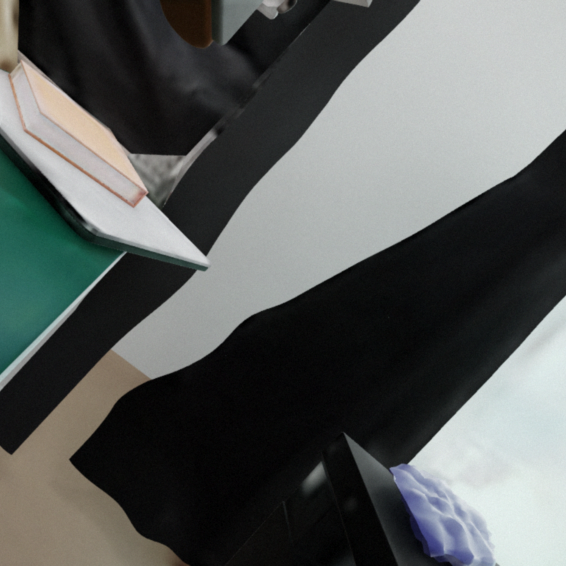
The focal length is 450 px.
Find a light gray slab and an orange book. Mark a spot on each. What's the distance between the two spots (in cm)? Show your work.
Light gray slab: pixel (141, 222), depth ≈ 59.5 cm
Orange book: pixel (77, 142), depth ≈ 54.3 cm
Gap across the image ≈ 10.8 cm
Depth gap = 59.5 − 54.3 = 5.2 cm
Straight-line distance = √(gap across the image² + depth gap²) = √(10.8² + 5.2²) = 12.0 cm
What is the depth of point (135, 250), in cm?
52.3
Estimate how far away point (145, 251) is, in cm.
54.3
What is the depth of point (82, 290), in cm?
36.2
